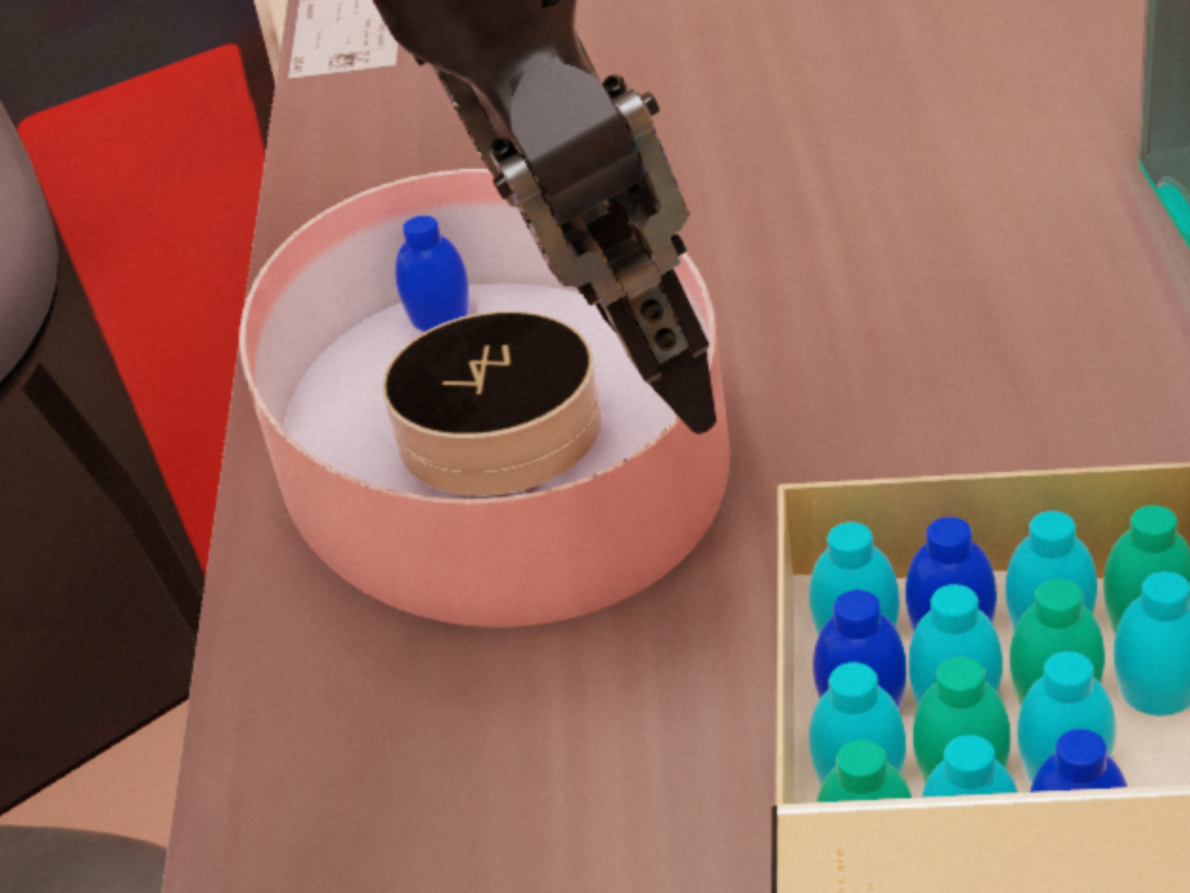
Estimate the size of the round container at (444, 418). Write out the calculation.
Physical size ≈ 7.1 cm
Opposite edges: (390, 419), (596, 386)
Size in pixels = sqrt((596 - 390)^2 + (419 - 386)^2) = 209 px
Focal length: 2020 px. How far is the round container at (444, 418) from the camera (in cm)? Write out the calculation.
Distance from the camera = focal length * physical size / size in pixels = 2020 * 7.1 / 209 = 68.6 cm
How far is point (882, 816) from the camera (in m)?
0.497
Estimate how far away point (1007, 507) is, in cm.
60.1
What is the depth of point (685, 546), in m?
0.661
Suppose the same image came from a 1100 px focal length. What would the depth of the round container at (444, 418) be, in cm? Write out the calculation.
Distance from the camera = focal length * physical size / size in pixels = 1100 * 7.1 / 209 = 37.4 cm
